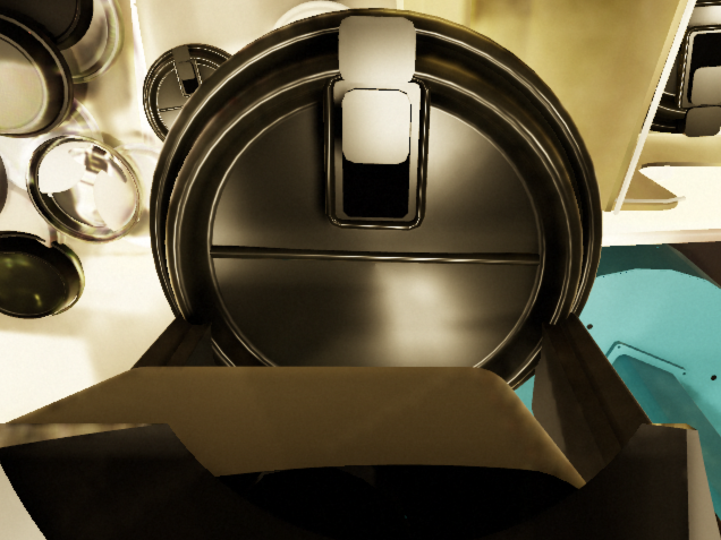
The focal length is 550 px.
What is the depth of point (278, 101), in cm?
9.0
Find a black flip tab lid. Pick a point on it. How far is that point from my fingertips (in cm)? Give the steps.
Where the fingertips would meet: pixel (378, 364), depth ≈ 11.2 cm
Black flip tab lid: pixel (450, 189), depth ≈ 9.9 cm
Ahead = object depth − fingertip depth = 9.9 − 11.2 = -1.3 cm
Right of the fingertips ≈ 1.4 cm
Down from the fingertips ≈ -3.5 cm
Straight-line distance = √(ahead² + right² + down²) = √((-1.3)² + 1.4² + (-3.5)²) = 4.0 cm
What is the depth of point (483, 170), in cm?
9.8
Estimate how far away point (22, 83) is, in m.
0.38
